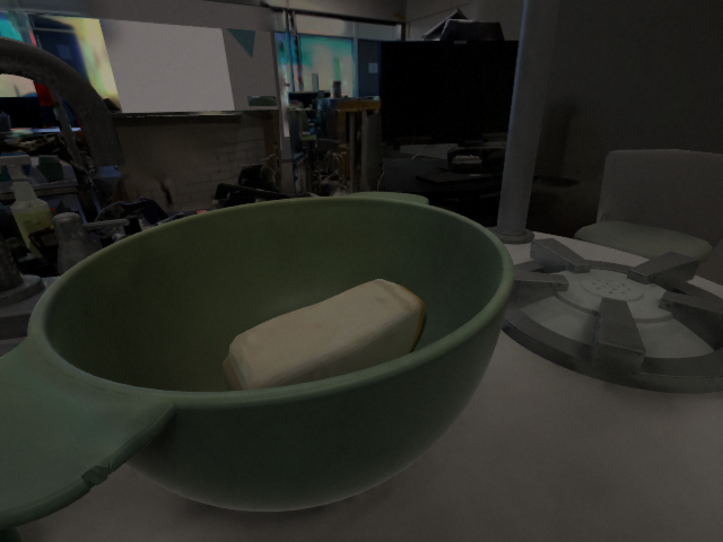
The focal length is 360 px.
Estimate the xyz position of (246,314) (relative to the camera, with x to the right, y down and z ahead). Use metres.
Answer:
(-0.048, 0.018, 0.150)

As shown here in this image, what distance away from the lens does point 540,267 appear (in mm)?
256

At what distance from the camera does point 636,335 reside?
6.05 inches

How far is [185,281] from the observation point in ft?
0.442

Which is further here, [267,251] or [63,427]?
[267,251]

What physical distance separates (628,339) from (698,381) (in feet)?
0.110

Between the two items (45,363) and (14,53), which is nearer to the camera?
(45,363)

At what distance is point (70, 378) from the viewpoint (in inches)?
2.18

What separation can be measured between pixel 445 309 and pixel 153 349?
0.100 meters

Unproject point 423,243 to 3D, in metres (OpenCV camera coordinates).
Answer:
(0.024, -0.011, 0.141)

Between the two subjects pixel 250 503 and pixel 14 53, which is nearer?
pixel 250 503

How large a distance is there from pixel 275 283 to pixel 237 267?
1.8cm

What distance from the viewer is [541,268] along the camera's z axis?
255 millimetres

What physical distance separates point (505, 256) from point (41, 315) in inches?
4.10

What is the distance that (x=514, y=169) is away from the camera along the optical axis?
1.009 feet

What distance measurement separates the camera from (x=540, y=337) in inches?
7.10

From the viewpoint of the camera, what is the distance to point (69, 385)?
0.054 metres
